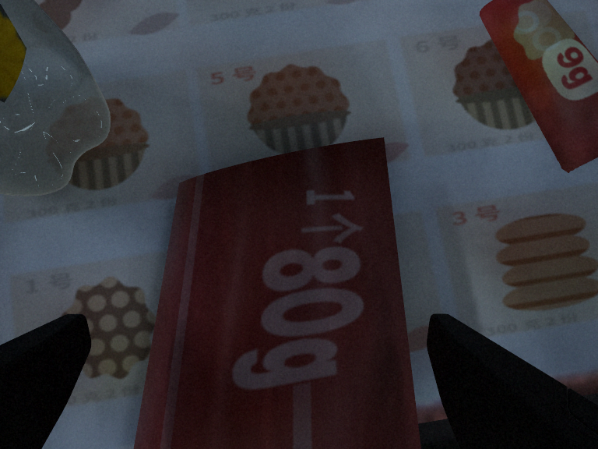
### What's the range from the camera to the point at (503, 104)?
1: 0.280 m 2: 0.095 m 3: 0.163 m
3: 0.163 m

### quick q: the point at (408, 104) farther from cam than the point at (374, 368)?
1: Yes 2: No
1: Yes

### Which is farther from the spot the photo was taken from, the point at (416, 431) or the point at (478, 146)?
1: the point at (478, 146) 2: the point at (416, 431)
1: the point at (478, 146)

### I want to know how far the point at (329, 30) is from the camera.
1: 0.354 m 2: 0.168 m
2: 0.168 m

